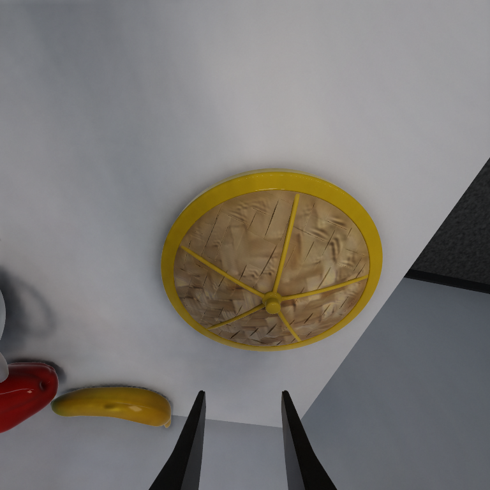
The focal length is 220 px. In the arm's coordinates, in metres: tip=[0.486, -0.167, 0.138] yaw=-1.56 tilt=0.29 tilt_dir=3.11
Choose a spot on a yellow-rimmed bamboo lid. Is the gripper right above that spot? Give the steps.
Yellow-rimmed bamboo lid: pixel (228, 267)
Going straight down, the gripper lands at: (245, 277)
Offset right in the picture ≈ -0.015 m
Offset up in the picture ≈ 0.007 m
Picture right, in the arm's axes = (cos(yaw), sin(yaw)) = (cos(-1.56), sin(-1.56)) = (0.011, -1.000)
Picture up, in the arm's axes = (-sin(yaw), cos(yaw)) = (1.000, 0.011)
Move = offset right * picture right + offset up * picture up = -0.015 * (0.011, -1.000) + 0.007 * (1.000, 0.011) = (0.007, 0.015) m
New position = tip + move = (0.486, -0.167) + (0.007, 0.015) = (0.493, -0.152) m
Length of the move = sqrt(0.007^2 + 0.015^2) = 0.017 m
Lined up (within 0.02 m)? 0.017 < 0.02, so yes
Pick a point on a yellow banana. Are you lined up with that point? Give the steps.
Yellow banana: pixel (116, 399)
Going straight down, the gripper lands at: (245, 277)
Offset right in the picture ≈ -0.192 m
Offset up in the picture ≈ -0.237 m
Picture right, in the arm's axes = (cos(yaw), sin(yaw)) = (cos(-1.56), sin(-1.56)) = (0.011, -1.000)
Picture up, in the arm's axes = (-sin(yaw), cos(yaw)) = (1.000, 0.011)
Move = offset right * picture right + offset up * picture up = -0.192 * (0.011, -1.000) + (-0.237) * (1.000, 0.011) = (-0.239, 0.189) m
New position = tip + move = (0.486, -0.167) + (-0.239, 0.189) = (0.247, 0.022) m
Length of the move = sqrt((-0.239)^2 + 0.189^2) = 0.305 m
Lined up (within 0.02 m)? 0.305 >= 0.02, so no
